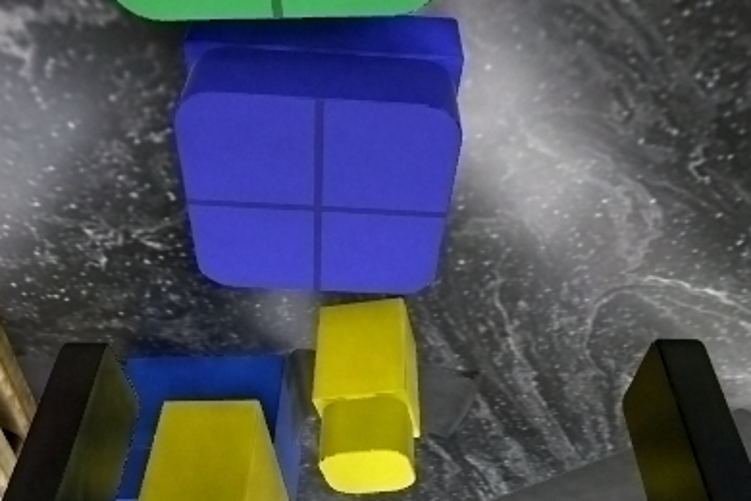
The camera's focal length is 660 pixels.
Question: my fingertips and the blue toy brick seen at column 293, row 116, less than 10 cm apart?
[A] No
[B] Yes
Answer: B

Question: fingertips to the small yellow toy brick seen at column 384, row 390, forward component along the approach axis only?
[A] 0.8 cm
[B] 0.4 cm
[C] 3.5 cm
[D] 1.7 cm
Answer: C

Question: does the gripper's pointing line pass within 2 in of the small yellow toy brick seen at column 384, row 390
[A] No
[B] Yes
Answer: A

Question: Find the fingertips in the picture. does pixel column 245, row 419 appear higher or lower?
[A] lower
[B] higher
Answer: A

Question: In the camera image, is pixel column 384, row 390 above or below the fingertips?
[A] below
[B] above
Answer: A

